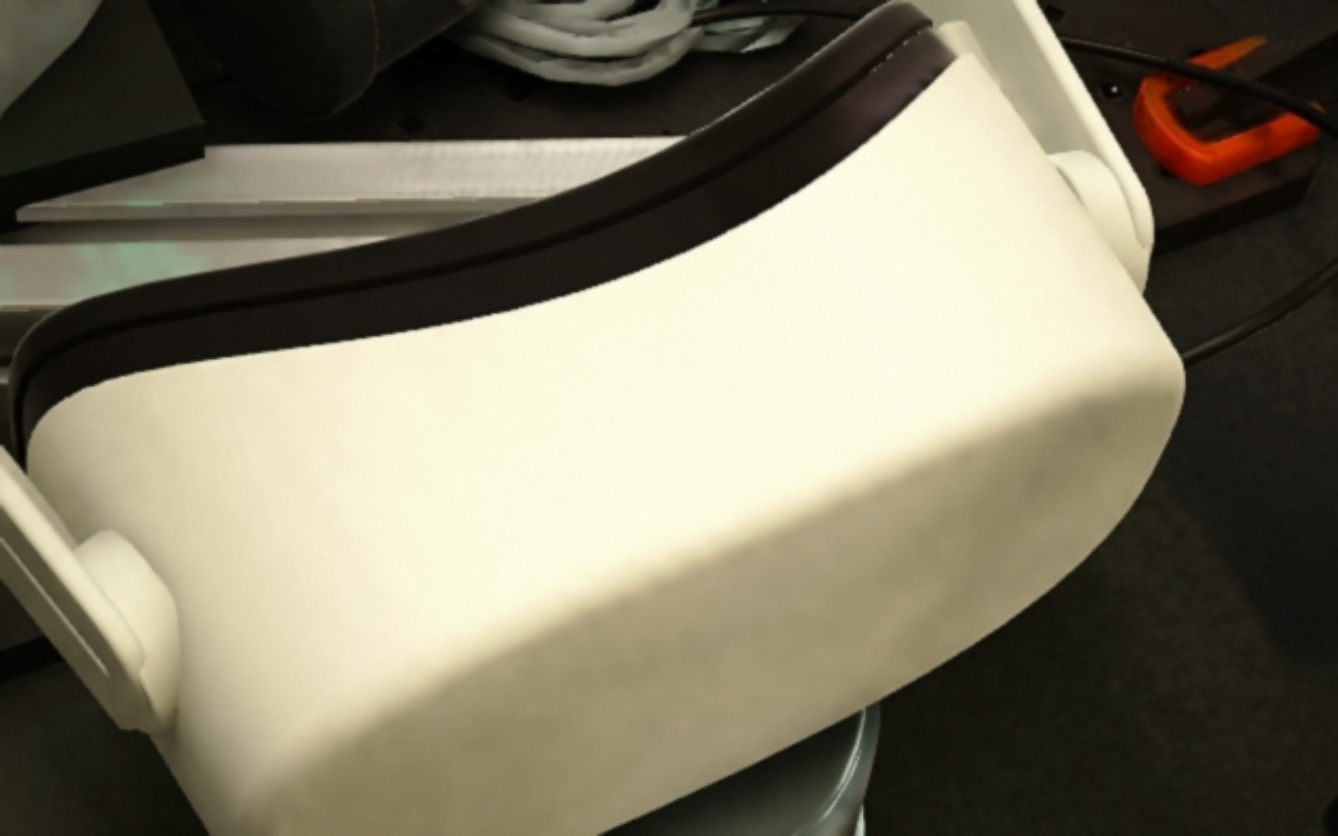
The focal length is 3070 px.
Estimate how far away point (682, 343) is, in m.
0.458
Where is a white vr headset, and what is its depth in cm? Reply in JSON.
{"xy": [532, 462], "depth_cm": 44.5}
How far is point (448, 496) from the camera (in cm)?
44.2
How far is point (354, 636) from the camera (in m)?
0.436
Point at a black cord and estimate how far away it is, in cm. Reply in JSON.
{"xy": [1332, 128], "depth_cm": 65.0}
